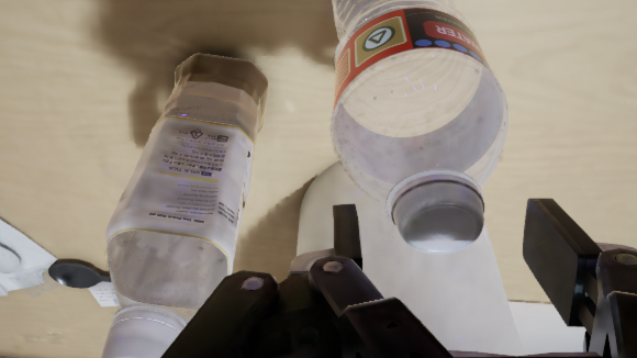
pixel x=506, y=221 vs the clear bottle at x=414, y=112 closest ... clear bottle at x=414, y=112
the white plastic spoon at x=6, y=257 camera depth (centimetres) ... 48.3
the black plastic spoon at x=84, y=278 depth value (centimetres) ... 50.2
distance between the clear bottle at x=414, y=112 and the black plastic spoon at x=84, y=278 (centimetres) ... 44.2
sensor-to-pixel x=560, y=86 distance (centimetres) ... 35.6
distance from camera to pixel x=330, y=267 (centimetres) ... 11.9
pixel x=369, y=325 camera distance (centimetres) ... 9.2
depth reading for pixel x=549, y=161 (centimetres) ... 39.9
